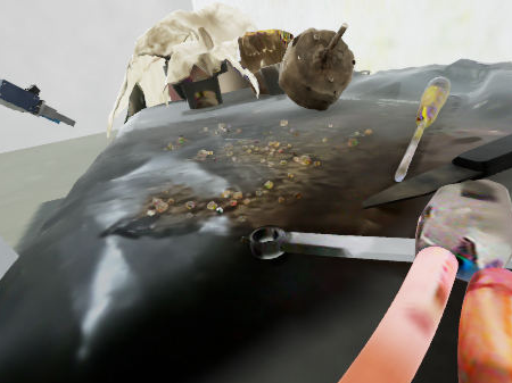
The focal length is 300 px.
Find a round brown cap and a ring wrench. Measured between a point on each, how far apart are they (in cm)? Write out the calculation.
Round brown cap: pixel (320, 85), depth ≈ 35.2 cm
Ring wrench: pixel (296, 244), depth ≈ 14.3 cm
Gap in the image plane ≈ 18.0 cm
Depth gap = 35.2 - 14.3 = 20.9 cm
Total distance = √(gap in the image plane² + depth gap²) = √(18.0² + 20.9²) = 27.6 cm
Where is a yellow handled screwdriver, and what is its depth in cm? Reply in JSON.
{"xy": [436, 92], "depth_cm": 29.6}
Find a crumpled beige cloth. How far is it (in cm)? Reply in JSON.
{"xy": [198, 46], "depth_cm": 50.3}
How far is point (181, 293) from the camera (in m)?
0.137
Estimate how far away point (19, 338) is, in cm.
12.8
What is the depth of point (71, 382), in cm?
10.6
